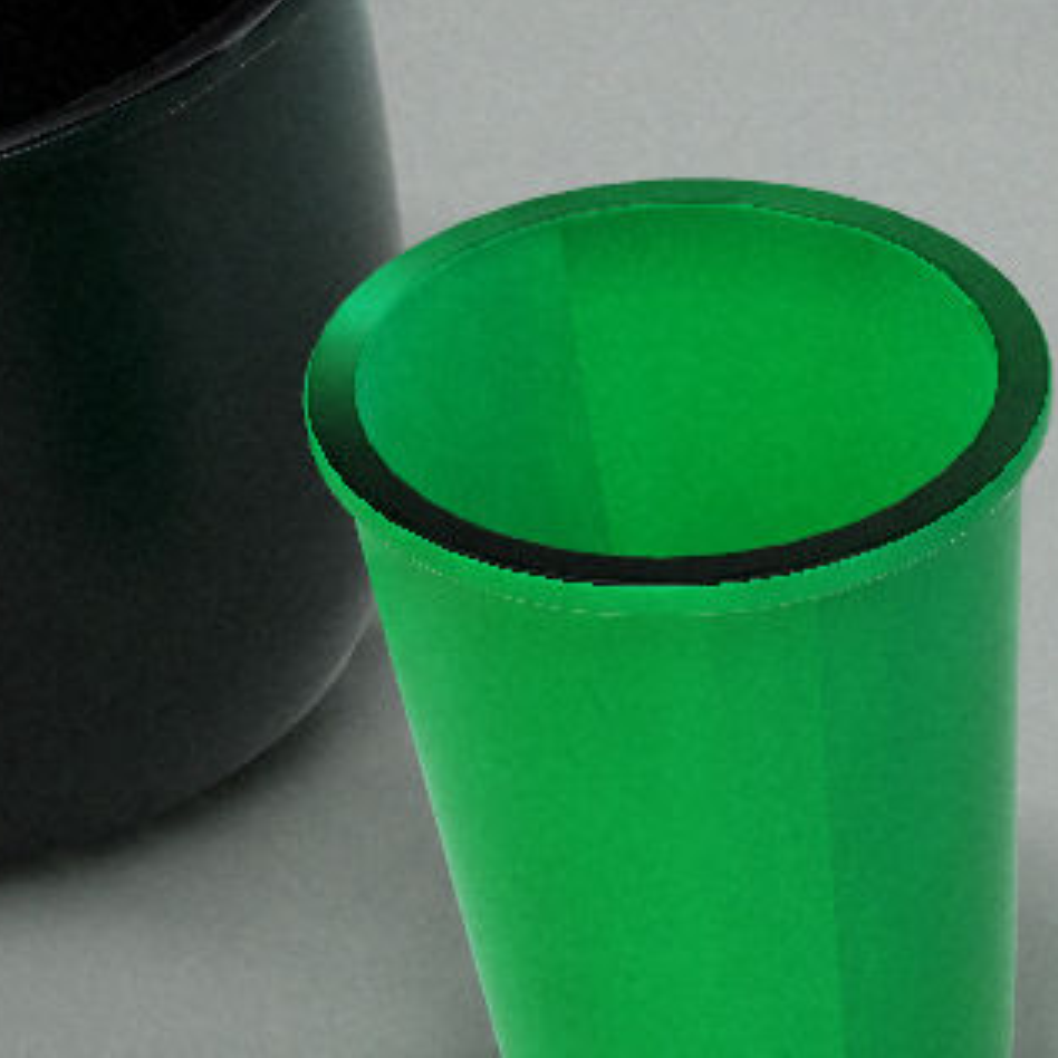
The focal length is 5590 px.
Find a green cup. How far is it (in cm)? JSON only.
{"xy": [554, 423], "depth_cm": 49.7}
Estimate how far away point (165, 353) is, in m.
0.512
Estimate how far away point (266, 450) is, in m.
0.527
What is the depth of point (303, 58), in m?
0.518
